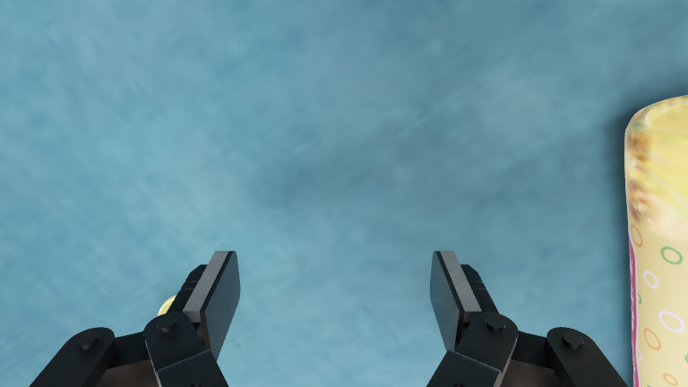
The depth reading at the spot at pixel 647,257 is 18.1 cm.
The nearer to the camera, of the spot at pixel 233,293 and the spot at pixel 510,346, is the spot at pixel 510,346.
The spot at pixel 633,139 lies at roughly 16.9 cm from the camera.
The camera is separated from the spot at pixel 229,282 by 14.9 cm.
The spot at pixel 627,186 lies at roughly 18.1 cm from the camera.
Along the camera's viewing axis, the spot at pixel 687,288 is 16.9 cm out.
